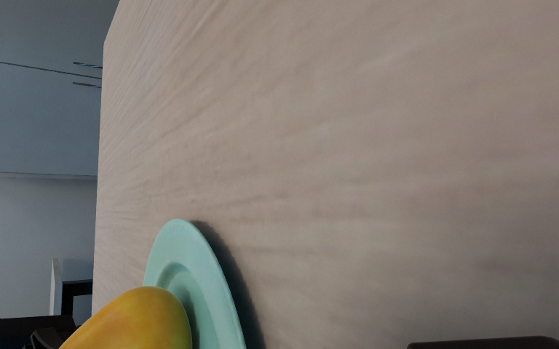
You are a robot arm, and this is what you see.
Along the camera's viewing axis, pixel <274, 65> is one hundred eighty-nine millimetres out.
The picture puts pixel <189, 113> at a depth of three hundred one millimetres.
The distance separating pixel <552, 145> and pixel <68, 339> is roughly two hundred fifty-nine millimetres.
The estimated depth of pixel <552, 145> from the camera is eighty-three millimetres.
From the viewpoint of this photo, pixel <514, 37> is ninety-one millimetres away.
Straight-line distance, pixel <92, 312> to pixel <380, 214>: eight hundred forty-eight millimetres.
Along the camera's viewing axis, pixel <68, 339> is two hundred twenty-eight millimetres out.
In this photo, of pixel <380, 214> and pixel <92, 312>, the one closer to the camera is pixel <380, 214>.
